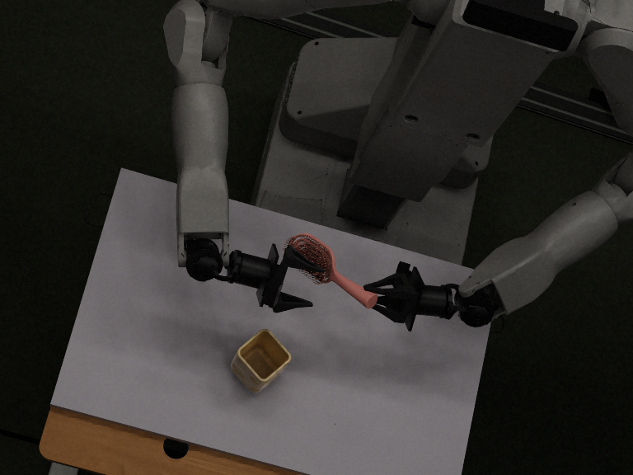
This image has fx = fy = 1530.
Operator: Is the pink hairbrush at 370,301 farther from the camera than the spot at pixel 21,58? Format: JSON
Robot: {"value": false}
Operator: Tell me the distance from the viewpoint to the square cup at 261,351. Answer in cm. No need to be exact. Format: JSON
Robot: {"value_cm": 297}
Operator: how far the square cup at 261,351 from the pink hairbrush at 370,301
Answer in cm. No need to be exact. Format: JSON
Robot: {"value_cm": 29}
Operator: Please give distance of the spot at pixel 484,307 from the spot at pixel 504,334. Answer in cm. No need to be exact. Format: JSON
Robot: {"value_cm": 94}
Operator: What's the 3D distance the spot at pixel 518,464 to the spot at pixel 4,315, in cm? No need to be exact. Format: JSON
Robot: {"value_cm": 127}
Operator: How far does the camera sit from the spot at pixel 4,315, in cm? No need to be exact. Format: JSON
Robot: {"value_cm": 354}
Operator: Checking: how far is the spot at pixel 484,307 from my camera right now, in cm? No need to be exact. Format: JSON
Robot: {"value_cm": 285}
